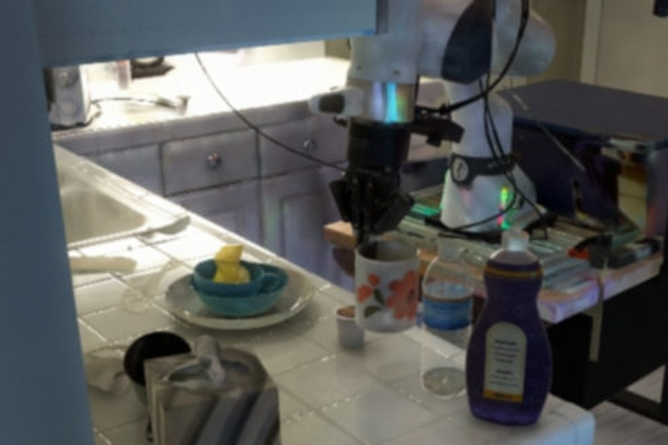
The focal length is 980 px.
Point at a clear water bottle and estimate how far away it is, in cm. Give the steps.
Position in the image: (446, 336)
Edge pixels: (446, 398), (448, 241)
Size in the image = sqrt((448 - 446)**2 + (398 - 241)**2) = 157 px
Physical size ~ 19.5 cm
Depth = focal length * physical size / size in the image = 980 * 19.5 / 157 = 121.7 cm
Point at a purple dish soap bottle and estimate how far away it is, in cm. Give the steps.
Position in the image: (521, 361)
Edge pixels: (469, 337), (547, 337)
Size in the image = 547 - 469 = 78 px
Physical size ~ 9.0 cm
Depth = focal length * physical size / size in the image = 980 * 9.0 / 78 = 113.1 cm
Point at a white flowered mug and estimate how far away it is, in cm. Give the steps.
Position in the image: (379, 311)
Edge pixels: (387, 240), (387, 332)
Size in the image = 332 - 240 = 92 px
Physical size ~ 12.6 cm
Depth = focal length * physical size / size in the image = 980 * 12.6 / 92 = 134.2 cm
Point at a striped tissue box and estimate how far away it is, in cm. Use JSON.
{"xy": [204, 423], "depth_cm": 95.0}
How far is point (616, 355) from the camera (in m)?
2.104
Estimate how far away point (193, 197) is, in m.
2.732
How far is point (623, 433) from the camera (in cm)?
294.0
